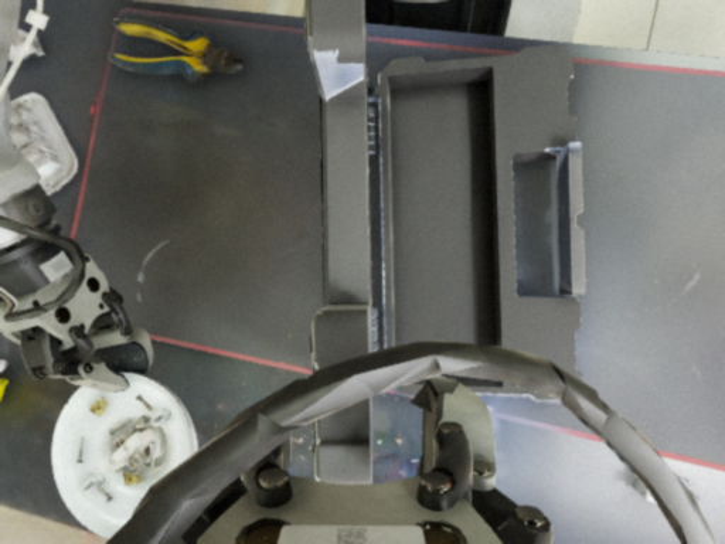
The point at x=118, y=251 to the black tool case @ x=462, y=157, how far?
roughly 38.4 cm
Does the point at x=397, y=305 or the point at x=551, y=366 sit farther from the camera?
It's the point at x=397, y=305.
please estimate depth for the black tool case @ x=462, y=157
That's 40.6 cm.
